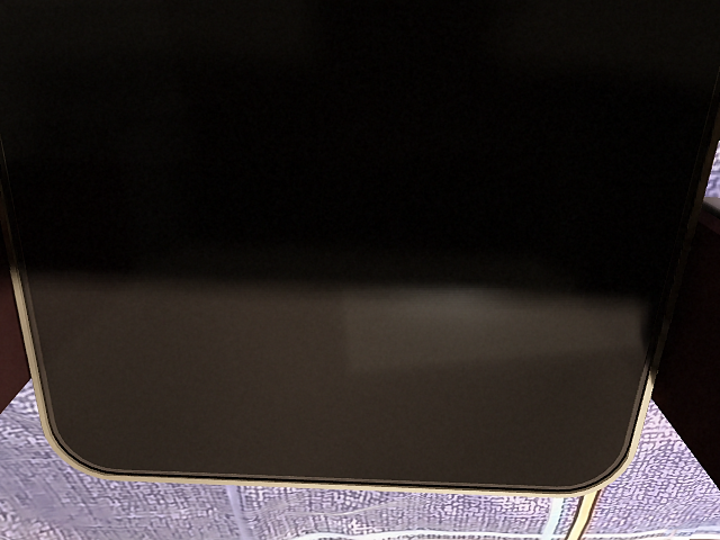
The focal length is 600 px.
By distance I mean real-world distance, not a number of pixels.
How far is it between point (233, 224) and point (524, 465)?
48 millimetres

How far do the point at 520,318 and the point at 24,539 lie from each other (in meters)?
0.32

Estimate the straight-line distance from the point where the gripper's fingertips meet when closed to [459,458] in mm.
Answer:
27

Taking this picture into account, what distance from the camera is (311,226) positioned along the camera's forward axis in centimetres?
6.6

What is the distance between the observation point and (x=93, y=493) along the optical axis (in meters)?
0.28

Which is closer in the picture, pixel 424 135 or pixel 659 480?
pixel 424 135

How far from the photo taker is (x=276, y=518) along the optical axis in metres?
0.30

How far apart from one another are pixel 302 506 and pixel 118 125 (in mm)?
263

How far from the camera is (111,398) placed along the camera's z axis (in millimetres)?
75

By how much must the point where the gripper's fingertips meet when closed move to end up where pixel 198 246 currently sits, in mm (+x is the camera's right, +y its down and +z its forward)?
(-16, -4, -9)

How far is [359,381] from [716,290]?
0.132ft

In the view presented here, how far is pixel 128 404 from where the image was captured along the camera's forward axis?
0.248 ft

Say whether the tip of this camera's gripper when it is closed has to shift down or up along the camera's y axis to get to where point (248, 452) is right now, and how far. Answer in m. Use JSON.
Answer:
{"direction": "down", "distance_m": 0.022}

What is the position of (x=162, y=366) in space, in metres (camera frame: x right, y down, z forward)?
(-0.024, 0.012, 0.073)

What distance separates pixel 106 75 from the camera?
61mm

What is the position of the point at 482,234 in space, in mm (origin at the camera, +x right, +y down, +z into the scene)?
(13, -4, 66)

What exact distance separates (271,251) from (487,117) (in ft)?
0.09

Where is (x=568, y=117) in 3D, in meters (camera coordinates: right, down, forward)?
(0.021, -0.015, 0.061)

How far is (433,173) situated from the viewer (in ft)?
0.21

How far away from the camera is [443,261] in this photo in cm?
6.8

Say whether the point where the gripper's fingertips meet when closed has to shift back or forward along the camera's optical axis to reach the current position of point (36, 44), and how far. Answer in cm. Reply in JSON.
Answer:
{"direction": "back", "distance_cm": 1.7}

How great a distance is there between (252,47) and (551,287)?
0.135 feet

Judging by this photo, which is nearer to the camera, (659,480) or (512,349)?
(512,349)

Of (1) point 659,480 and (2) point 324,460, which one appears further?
(1) point 659,480

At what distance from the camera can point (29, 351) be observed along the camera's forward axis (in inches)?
2.86
